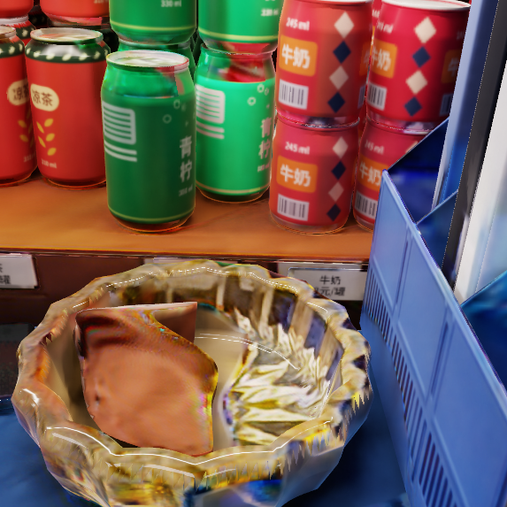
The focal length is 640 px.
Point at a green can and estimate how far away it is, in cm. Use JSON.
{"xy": [139, 201], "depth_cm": 45.8}
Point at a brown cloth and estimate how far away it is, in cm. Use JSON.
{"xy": [141, 393], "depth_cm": 35.2}
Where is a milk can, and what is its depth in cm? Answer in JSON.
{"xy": [304, 165], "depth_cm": 46.5}
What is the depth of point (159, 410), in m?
0.35
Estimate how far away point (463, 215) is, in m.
0.30
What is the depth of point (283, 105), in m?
0.46
